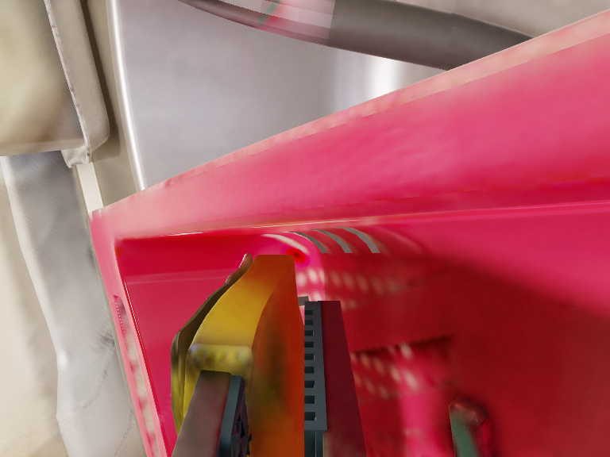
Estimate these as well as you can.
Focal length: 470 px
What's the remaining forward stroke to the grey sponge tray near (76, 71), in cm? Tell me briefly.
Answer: Looks like 14 centimetres.
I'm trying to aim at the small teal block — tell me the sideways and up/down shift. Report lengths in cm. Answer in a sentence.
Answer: Move 6 centimetres to the right and 4 centimetres down.
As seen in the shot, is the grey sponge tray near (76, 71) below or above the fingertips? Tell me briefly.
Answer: In the shot, the grey sponge tray near (76, 71) is above the fingertips.
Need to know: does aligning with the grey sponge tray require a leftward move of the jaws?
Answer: yes
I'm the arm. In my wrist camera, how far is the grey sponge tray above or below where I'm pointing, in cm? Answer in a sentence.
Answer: Offset is 5 centimetres up.
